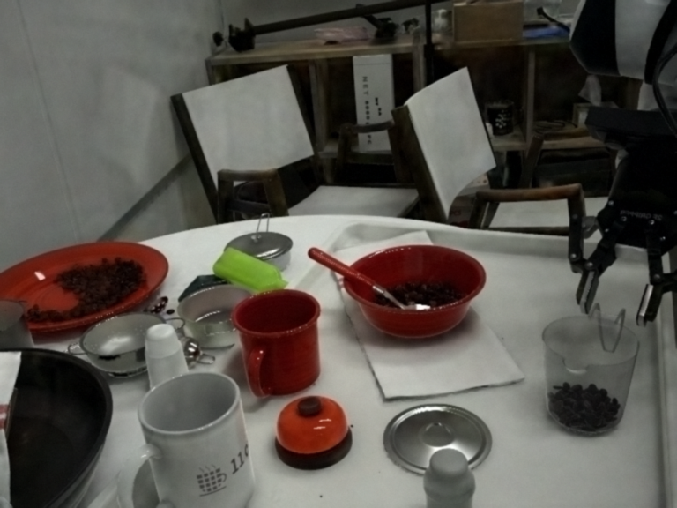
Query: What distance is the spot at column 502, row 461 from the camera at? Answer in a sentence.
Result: Along the camera's viewing axis, the spot at column 502, row 461 is 595 millimeters out.
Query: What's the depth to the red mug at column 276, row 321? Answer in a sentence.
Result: The depth of the red mug at column 276, row 321 is 754 millimeters.
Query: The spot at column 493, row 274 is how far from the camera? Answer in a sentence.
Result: The spot at column 493, row 274 is at a depth of 906 millimeters.
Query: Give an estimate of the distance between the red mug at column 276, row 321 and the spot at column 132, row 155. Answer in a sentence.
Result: The red mug at column 276, row 321 and the spot at column 132, row 155 are 1124 millimeters apart.
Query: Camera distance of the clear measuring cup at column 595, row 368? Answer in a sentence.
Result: Looking through the camera, the clear measuring cup at column 595, row 368 is about 574 millimeters away.
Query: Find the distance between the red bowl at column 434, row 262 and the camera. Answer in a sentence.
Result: The estimated depth of the red bowl at column 434, row 262 from the camera is 857 millimeters.
